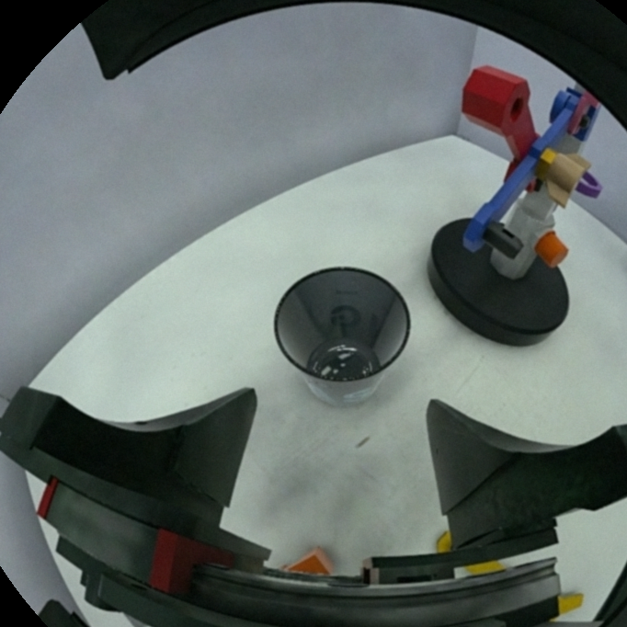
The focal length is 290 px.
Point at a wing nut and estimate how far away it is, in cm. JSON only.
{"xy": [569, 172], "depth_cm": 11.2}
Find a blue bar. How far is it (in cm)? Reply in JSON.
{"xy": [496, 236], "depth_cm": 13.1}
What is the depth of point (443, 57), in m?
0.404
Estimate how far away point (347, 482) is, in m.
0.217
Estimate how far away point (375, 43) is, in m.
0.308
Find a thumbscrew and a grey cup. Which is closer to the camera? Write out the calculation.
Thumbscrew: at (548, 248), depth ≈ 22.2 cm
Grey cup: at (337, 370), depth ≈ 26.3 cm
Comparison: 22.2 < 26.3
Answer: thumbscrew
